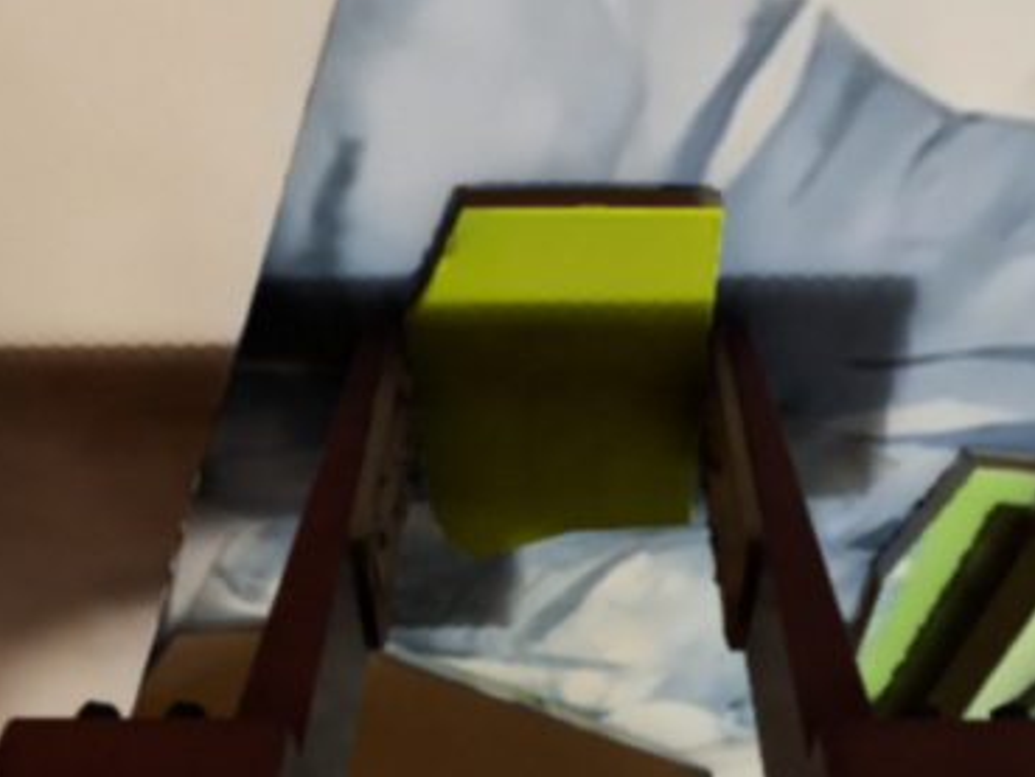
How wide should I open the fingers to get around the yellow-green tile at pixel (x=517, y=298)? Answer: 42 mm
